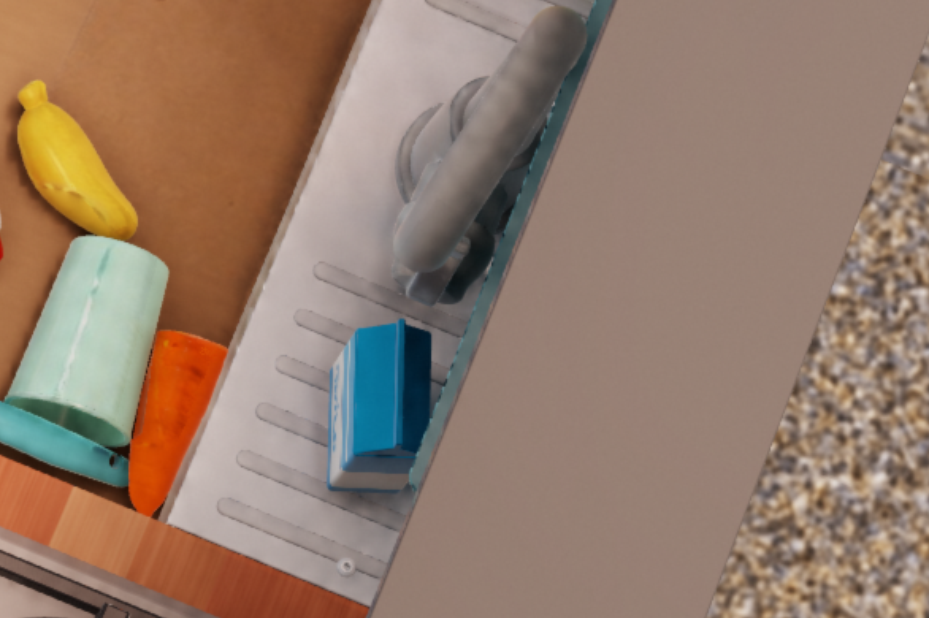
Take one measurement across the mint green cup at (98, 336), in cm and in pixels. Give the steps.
Real span ≈ 4.2 cm
Opposite edges: (41, 312), (148, 358)
Span in the image = sqrt((148 - 41)^2 + (358 - 312)^2) = 116 px
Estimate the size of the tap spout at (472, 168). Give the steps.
Real span ≈ 9.5 cm
Opposite edges: (415, 270), (565, 7)
Span in the image = sqrt((565 - 415)^2 + (270 - 7)^2) = 303 px
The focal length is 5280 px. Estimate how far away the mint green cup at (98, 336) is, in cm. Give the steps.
Depth = focal length * real span / span in the image = 5280 * 4.2 / 116 = 191.2 cm
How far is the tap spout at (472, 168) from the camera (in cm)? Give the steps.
Depth = focal length * real span / span in the image = 5280 * 9.5 / 303 = 165.5 cm
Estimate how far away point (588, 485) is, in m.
1.314
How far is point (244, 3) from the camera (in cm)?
197.3
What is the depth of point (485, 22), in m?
1.882
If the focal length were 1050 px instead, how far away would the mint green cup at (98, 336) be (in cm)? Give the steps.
Depth = focal length * real span / span in the image = 1050 * 4.2 / 116 = 38.0 cm
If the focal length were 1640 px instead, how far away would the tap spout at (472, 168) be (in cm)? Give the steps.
Depth = focal length * real span / span in the image = 1640 * 9.5 / 303 = 51.4 cm
